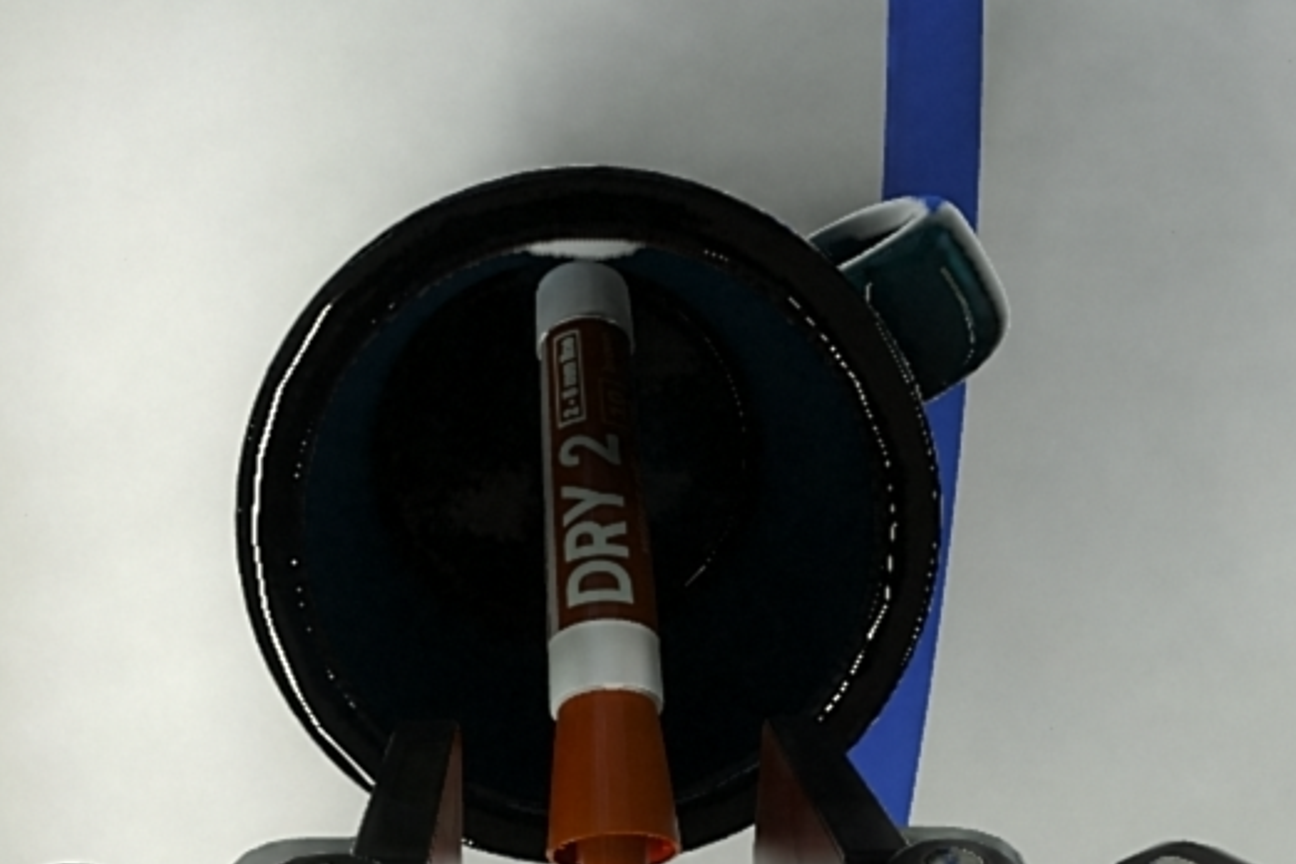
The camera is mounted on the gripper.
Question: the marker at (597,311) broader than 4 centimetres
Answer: no

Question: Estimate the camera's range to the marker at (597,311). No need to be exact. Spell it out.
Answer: twenty-one centimetres

